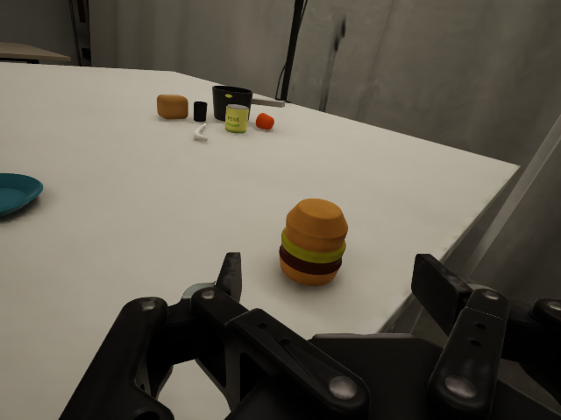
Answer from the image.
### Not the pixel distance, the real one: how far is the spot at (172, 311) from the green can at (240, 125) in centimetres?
57.4cm

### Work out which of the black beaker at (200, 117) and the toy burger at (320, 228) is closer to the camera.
the toy burger

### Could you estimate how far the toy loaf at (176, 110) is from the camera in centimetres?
67.2cm

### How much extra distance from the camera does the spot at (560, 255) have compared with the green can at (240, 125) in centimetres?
64.2cm

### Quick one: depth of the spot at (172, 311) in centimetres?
10.7cm

